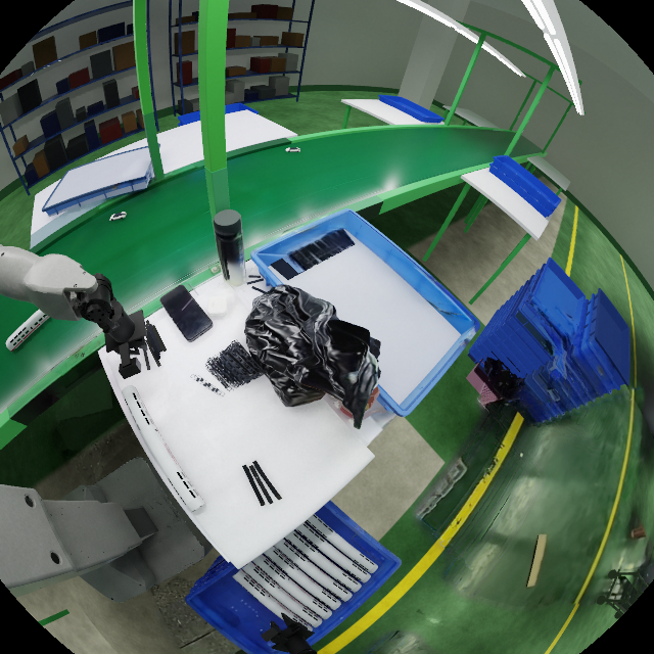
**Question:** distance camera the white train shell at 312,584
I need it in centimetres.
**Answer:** about 58.7 cm

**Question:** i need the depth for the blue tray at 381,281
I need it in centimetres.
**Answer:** about 83.4 cm

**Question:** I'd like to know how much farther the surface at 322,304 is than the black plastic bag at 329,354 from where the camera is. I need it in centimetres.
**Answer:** about 9.2 cm

